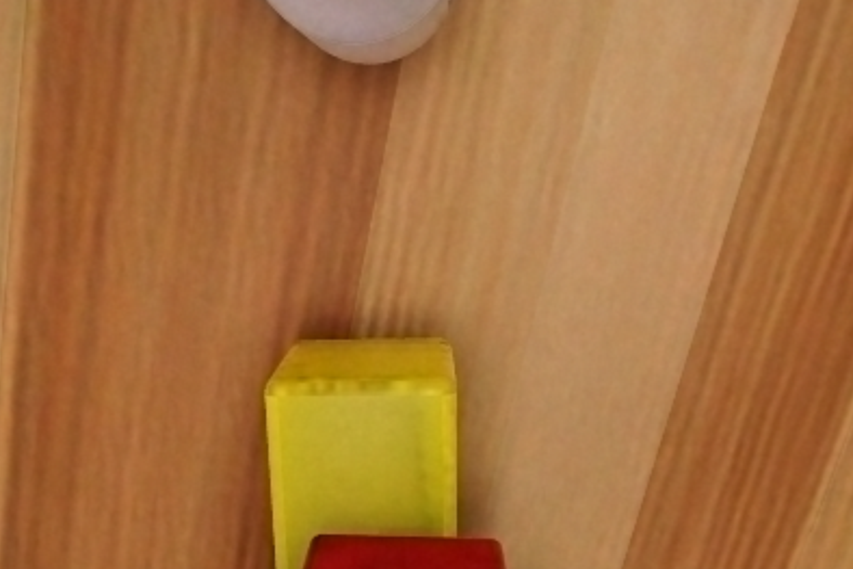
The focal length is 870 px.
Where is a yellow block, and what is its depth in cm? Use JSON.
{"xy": [375, 397], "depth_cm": 12.9}
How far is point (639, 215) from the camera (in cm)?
14.9
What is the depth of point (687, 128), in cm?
14.5
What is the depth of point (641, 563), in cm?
16.7
